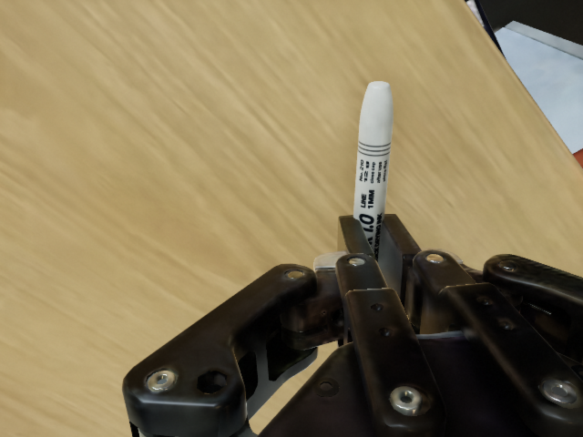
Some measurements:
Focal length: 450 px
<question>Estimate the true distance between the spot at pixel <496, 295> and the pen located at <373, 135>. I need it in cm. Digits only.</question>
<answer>6.5</answer>
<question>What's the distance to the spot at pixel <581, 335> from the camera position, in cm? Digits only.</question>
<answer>10.8</answer>
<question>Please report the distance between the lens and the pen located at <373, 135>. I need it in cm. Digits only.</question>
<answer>14.4</answer>
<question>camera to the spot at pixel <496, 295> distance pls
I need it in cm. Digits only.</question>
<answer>10.1</answer>
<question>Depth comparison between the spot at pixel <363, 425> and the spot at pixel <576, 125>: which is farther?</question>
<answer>spot at pixel <576, 125></answer>
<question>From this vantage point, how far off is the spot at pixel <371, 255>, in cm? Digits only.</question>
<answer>13.7</answer>
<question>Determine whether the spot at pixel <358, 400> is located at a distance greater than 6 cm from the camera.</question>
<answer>yes</answer>
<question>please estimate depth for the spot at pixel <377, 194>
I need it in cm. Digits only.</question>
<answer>15.5</answer>
